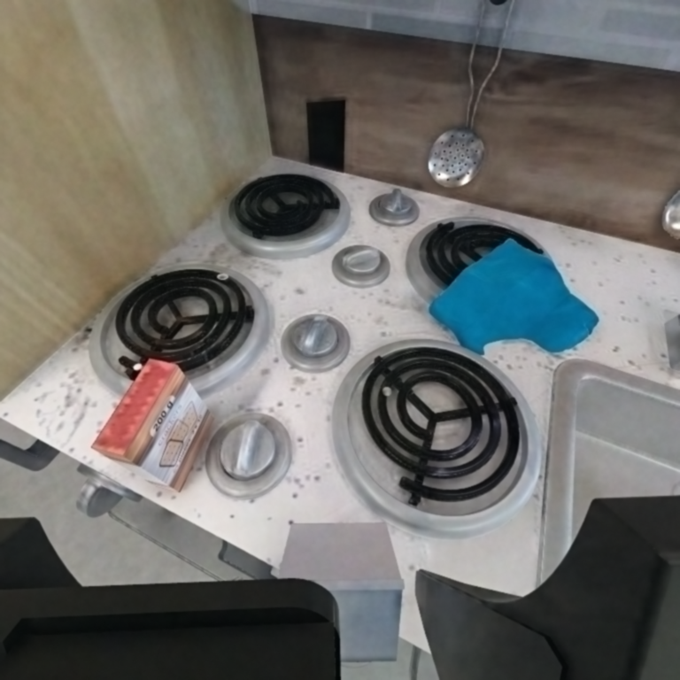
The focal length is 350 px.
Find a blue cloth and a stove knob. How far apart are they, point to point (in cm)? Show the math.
Blue cloth: pixel (498, 289), depth ≈ 27.4 cm
Stove knob: pixel (251, 443), depth ≈ 21.1 cm
Gap across the image ≈ 20.3 cm
Depth gap = 27.4 − 21.1 = 6.3 cm
Distance = √(gap across the image² + depth gap²) = √(20.3² + 6.3²) = 21.3 cm
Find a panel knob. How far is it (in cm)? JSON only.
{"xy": [90, 498], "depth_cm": 24.6}
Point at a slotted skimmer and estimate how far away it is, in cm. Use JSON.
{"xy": [448, 140], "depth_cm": 34.1}
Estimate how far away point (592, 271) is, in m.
0.328
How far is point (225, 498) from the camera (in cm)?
21.0
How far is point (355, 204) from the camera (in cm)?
38.7
